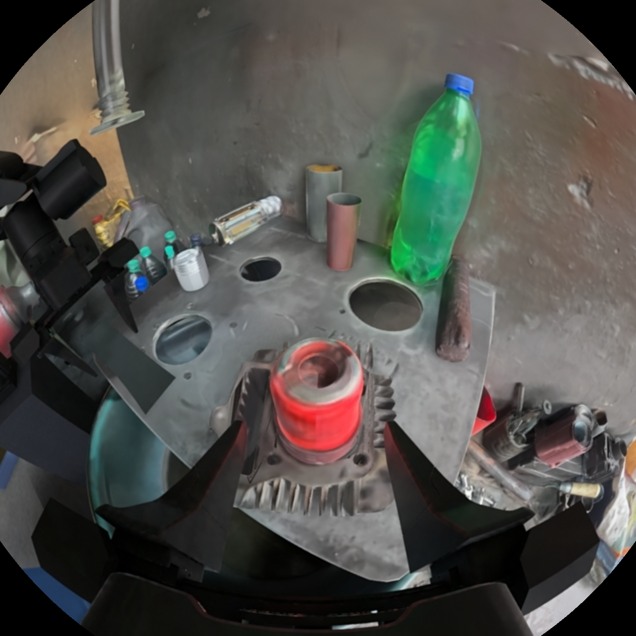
depth from camera for the cream yellow cylinder at column 567, row 488 -> 0.330 metres.
depth of the short silvery cylinder at column 191, row 271 -> 0.319 metres.
Now find how far the short silvery cylinder at column 191, row 271 is from the cream yellow cylinder at column 567, row 488. -> 0.867 metres.
what depth is the brown rod at column 455, row 345 at -> 0.246 metres.
So how far away from us is the point at column 64, row 412 in this picture? -> 0.278 metres.
